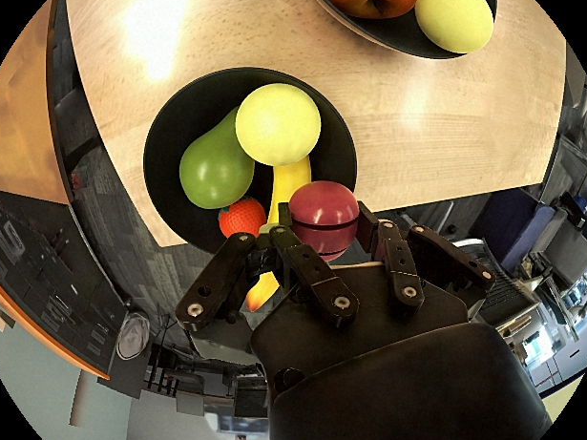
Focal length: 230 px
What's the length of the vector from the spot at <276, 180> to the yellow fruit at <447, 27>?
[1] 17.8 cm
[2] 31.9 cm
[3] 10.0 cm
1
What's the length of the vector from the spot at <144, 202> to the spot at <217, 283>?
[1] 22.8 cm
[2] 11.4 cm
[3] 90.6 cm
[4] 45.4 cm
1
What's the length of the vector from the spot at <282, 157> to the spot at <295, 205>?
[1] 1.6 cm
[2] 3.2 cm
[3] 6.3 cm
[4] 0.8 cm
2
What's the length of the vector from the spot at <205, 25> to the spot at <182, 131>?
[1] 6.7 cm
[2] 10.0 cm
2
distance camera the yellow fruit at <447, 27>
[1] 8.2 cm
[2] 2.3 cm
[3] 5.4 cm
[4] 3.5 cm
1
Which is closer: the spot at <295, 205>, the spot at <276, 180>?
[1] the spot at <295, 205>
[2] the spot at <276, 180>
1
